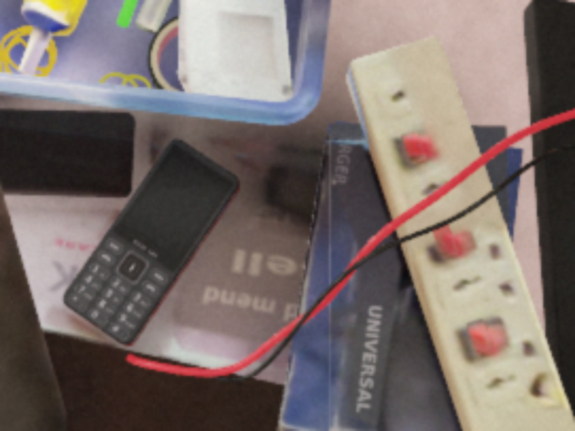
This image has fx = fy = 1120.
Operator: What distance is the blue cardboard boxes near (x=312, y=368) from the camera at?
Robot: It's 0.596 m away.
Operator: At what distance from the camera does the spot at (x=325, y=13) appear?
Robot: Approximately 0.592 m.
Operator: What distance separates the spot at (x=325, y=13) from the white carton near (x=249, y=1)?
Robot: That's roughly 0.059 m.
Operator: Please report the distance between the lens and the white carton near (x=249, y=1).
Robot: Estimated at 0.631 m.
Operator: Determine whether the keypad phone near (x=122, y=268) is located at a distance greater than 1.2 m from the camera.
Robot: no
